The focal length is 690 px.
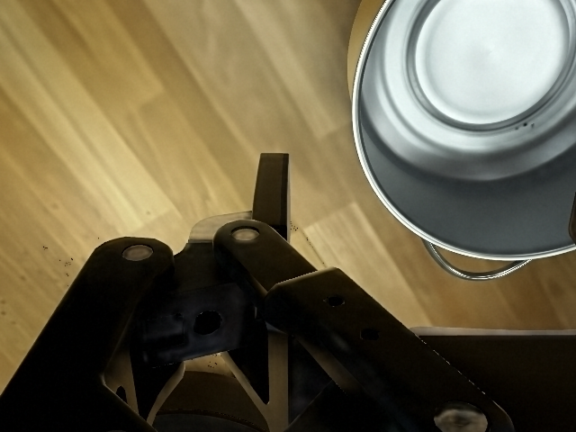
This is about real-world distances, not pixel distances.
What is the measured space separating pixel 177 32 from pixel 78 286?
16.9cm

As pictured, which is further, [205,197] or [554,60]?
[205,197]

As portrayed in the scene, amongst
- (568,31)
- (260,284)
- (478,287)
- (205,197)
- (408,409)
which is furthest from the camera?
(478,287)

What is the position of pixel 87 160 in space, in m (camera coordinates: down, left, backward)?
(-0.023, 0.082, -0.283)

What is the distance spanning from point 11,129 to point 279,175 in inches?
6.58

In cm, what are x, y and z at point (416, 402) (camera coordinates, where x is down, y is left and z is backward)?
(2.2, -1.5, -8.0)

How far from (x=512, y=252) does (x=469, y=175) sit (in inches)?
1.99

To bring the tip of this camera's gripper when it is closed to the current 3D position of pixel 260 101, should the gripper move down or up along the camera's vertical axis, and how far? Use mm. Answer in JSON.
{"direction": "up", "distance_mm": 36}

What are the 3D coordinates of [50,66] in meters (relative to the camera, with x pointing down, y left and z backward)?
(-0.057, 0.091, -0.263)

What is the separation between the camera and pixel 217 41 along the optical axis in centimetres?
26.1

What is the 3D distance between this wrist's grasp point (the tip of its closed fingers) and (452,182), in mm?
116

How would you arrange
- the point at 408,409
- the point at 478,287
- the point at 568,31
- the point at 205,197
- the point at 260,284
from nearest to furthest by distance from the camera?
the point at 408,409 < the point at 260,284 < the point at 568,31 < the point at 205,197 < the point at 478,287

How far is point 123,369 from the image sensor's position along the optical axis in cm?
10.2

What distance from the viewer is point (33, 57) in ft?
0.857

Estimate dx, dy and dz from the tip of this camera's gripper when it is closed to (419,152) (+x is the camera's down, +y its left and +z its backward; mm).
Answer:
(-17, -19, -108)

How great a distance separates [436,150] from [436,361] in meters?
0.206

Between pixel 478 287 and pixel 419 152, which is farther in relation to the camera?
pixel 478 287

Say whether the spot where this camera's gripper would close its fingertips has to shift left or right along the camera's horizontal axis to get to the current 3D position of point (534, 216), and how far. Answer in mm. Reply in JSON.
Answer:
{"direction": "right", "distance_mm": 59}

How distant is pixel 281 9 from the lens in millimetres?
255

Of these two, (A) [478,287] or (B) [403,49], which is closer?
(B) [403,49]

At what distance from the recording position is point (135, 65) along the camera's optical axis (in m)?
0.264

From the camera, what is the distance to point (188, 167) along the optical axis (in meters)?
0.286

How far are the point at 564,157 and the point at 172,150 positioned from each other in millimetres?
160

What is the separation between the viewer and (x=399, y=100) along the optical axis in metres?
0.273

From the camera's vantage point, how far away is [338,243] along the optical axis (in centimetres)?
30.6

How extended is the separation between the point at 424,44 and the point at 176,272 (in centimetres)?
17.2

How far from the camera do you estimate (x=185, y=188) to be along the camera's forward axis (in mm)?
290
